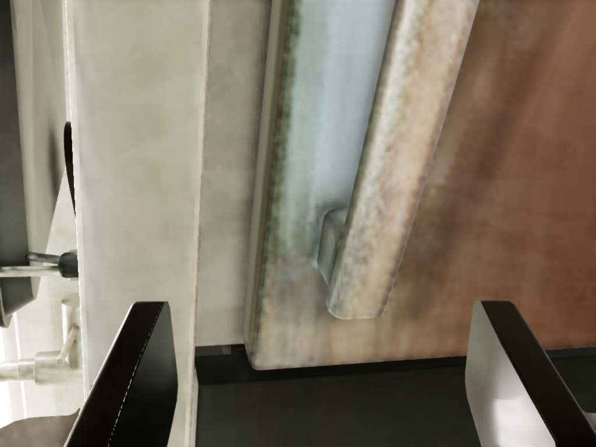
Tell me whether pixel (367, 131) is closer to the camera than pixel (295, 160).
Yes
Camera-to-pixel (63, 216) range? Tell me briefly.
Estimated at 0.817 metres.
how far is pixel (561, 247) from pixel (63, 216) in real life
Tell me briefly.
0.720 metres or so.
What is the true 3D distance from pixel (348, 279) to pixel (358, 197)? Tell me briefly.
Straight line: 0.029 metres.
